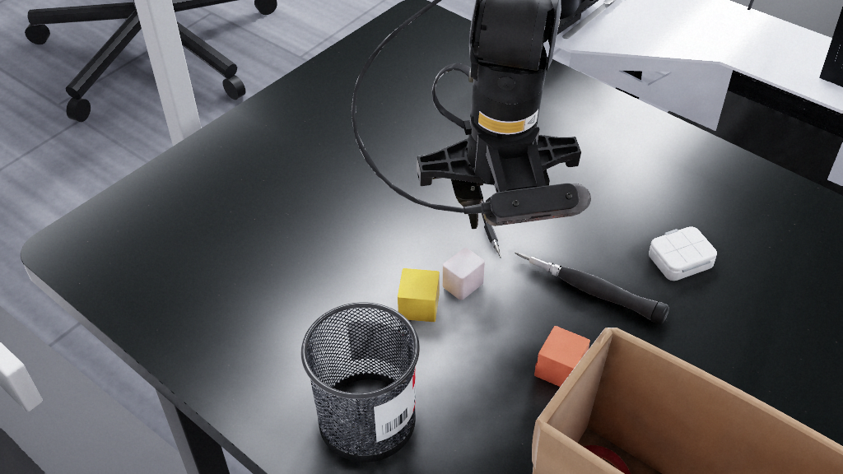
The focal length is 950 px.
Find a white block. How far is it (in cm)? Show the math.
Position in the image: (456, 272)
Endpoints: (444, 288), (482, 258)
Size in the image = √((482 − 444)² + (288 − 258)²) = 48 px
Physical size ≈ 4.6 cm
Distance from the camera = focal length × physical size ÷ size in the image = 950 × 4.6 ÷ 48 = 91.0 cm
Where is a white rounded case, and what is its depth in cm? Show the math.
Position in the image: (681, 246)
Endpoints: (654, 262), (709, 242)
Size in the image = √((709 − 654)² + (262 − 242)²) = 59 px
Physical size ≈ 5.5 cm
Distance from the camera = focal length × physical size ÷ size in the image = 950 × 5.5 ÷ 59 = 88.6 cm
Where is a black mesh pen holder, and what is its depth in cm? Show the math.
Position in the image: (376, 420)
Endpoints: (348, 303), (387, 457)
Size in the image = √((387 − 348)² + (457 − 303)²) = 159 px
Physical size ≈ 12.9 cm
Distance from the camera = focal length × physical size ÷ size in the image = 950 × 12.9 ÷ 159 = 77.1 cm
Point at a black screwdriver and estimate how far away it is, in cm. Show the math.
Position in the image: (651, 309)
Endpoints: (516, 251), (666, 316)
Size in the image = √((666 − 516)² + (316 − 251)²) = 163 px
Physical size ≈ 15.3 cm
Distance from the camera = focal length × physical size ÷ size in the image = 950 × 15.3 ÷ 163 = 89.2 cm
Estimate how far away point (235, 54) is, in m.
2.414
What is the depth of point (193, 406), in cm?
80.0
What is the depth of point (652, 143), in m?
1.024
